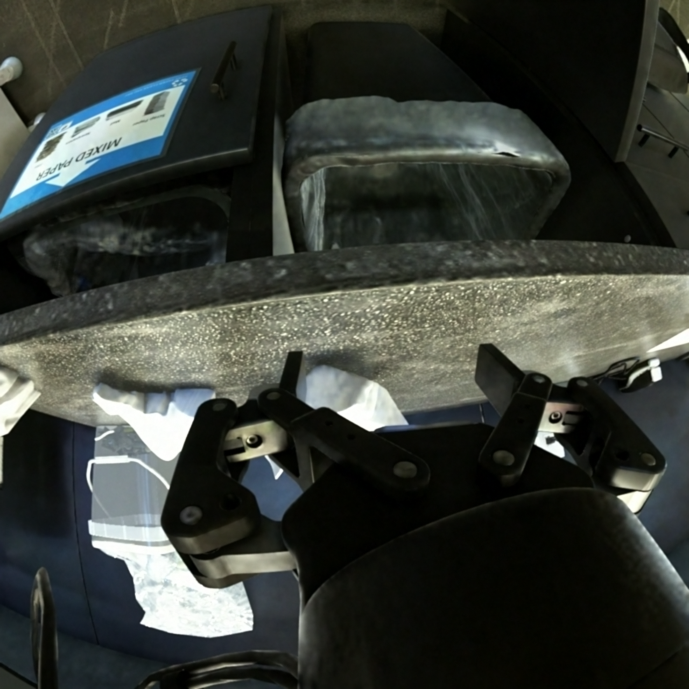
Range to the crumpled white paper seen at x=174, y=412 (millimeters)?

330

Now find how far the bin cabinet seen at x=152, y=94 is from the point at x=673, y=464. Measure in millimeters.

1598

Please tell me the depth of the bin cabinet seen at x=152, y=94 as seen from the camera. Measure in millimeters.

335

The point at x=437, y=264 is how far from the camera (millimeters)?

217

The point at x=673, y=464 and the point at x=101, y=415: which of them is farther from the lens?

point at x=673, y=464

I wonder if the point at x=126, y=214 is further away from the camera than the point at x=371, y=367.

yes

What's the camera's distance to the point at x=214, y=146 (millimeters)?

285

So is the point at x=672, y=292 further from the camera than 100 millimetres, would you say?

yes

